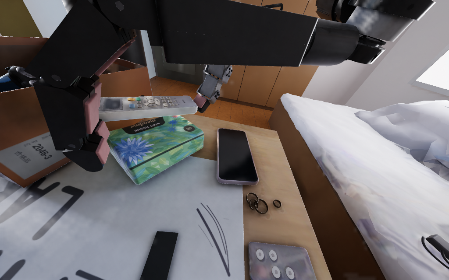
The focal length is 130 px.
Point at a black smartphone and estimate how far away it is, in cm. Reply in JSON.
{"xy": [228, 171], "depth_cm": 24.7}
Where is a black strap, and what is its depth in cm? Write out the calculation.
Position in the image: (167, 243)
Endpoints: (148, 253), (171, 259)
Apparent size = sqrt((171 - 148)**2 + (259 - 253)**2) = 24 px
True size ~ 2.8 cm
Distance = focal length * true size / apparent size = 130 * 2.8 / 24 = 15.2 cm
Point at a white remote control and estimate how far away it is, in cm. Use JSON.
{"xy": [162, 106], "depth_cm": 20.0}
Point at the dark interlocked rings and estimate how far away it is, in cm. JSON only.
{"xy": [249, 205], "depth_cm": 21.2}
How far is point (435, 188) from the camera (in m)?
0.77
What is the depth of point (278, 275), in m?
0.16
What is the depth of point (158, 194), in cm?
20.6
